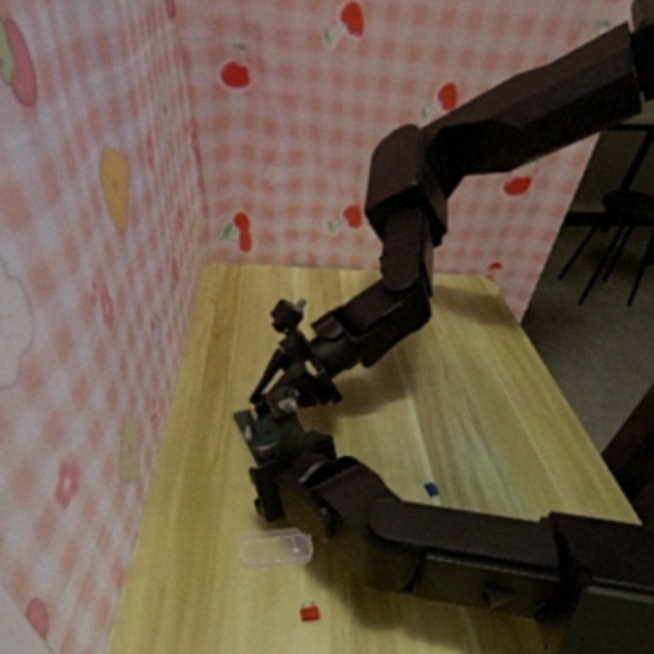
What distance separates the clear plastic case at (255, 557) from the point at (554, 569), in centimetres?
28.6 centimetres
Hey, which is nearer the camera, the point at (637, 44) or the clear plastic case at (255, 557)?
The clear plastic case at (255, 557)
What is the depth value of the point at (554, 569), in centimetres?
33.4 centimetres
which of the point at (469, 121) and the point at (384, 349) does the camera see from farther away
The point at (469, 121)
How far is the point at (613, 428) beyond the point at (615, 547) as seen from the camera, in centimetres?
144.0 centimetres
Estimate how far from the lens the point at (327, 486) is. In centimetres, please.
41.1 centimetres
